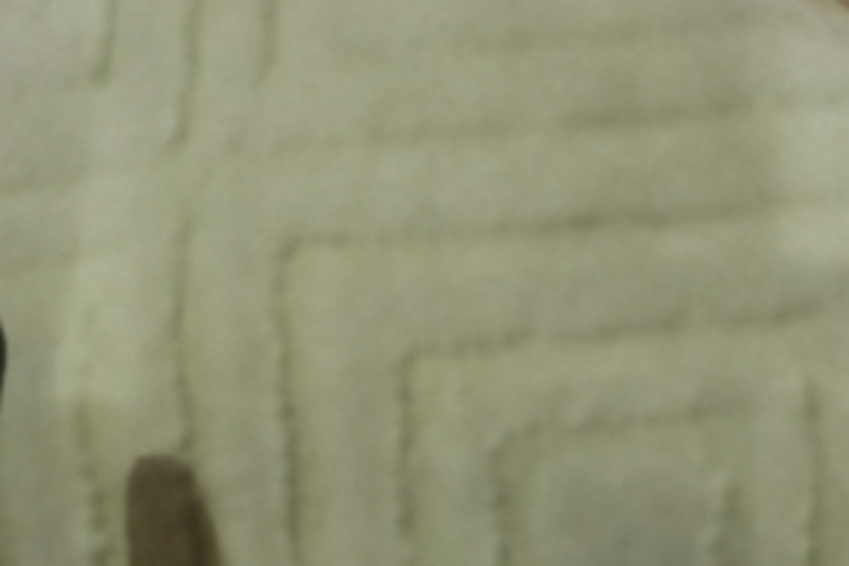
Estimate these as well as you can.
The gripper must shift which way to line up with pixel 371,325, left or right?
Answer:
left
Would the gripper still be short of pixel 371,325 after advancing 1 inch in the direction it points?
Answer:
no
